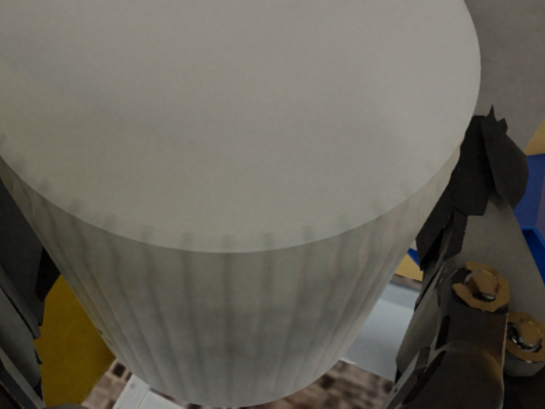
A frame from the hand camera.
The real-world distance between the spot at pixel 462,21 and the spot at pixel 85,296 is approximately 3 inches.
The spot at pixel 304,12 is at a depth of 3 inches.
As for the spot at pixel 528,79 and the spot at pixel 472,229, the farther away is the spot at pixel 528,79.
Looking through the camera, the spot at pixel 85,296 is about 4 inches away.
